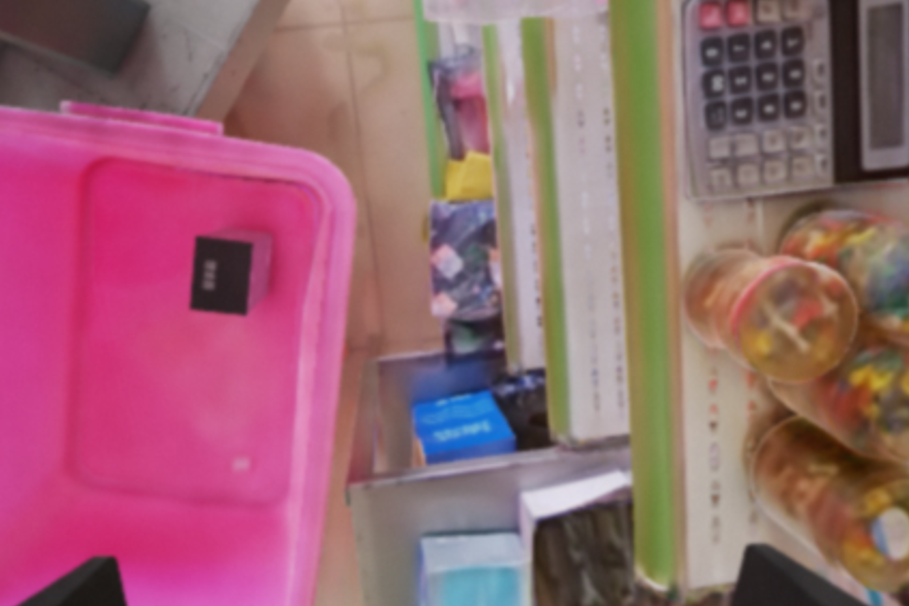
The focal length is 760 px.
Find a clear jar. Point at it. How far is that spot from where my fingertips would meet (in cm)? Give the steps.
Where the fingertips would meet: pixel (432, 583), depth ≈ 11.1 cm
Clear jar: pixel (811, 306), depth ≈ 37.5 cm
Ahead = object depth − fingertip depth = 37.5 − 11.1 = 26.4 cm
Right of the fingertips ≈ 17.7 cm
Down from the fingertips ≈ -4.4 cm
Total distance = √(ahead² + right² + down²) = √(26.4² + 17.7² + (-4.4)²) = 32.1 cm
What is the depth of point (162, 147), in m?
0.678
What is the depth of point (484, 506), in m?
0.767
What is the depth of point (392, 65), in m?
1.395
